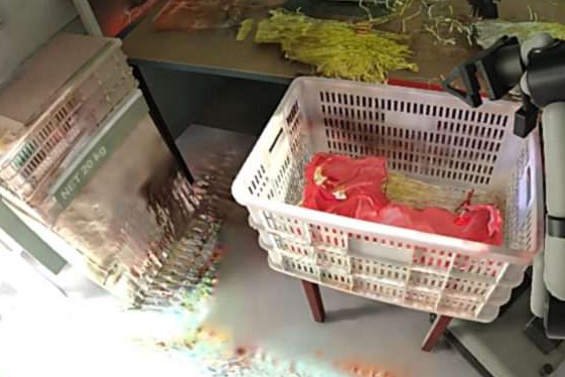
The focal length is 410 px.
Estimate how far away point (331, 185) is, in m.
1.089
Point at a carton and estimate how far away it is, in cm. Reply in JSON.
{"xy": [57, 198], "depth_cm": 110.2}
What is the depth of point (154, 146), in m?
1.508
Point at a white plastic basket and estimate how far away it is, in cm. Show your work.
Location: (507, 186)
Endpoints: (375, 299), (408, 87)
Size in pixels = sqrt((408 - 375)^2 + (299 - 87)^2) = 215 px
True size ≈ 52.4 cm
Distance = focal length * true size / size in pixels = 410 * 52.4 / 215 = 99.9 cm
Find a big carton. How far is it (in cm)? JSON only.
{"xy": [133, 180], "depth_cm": 143.8}
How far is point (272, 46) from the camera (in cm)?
121.9
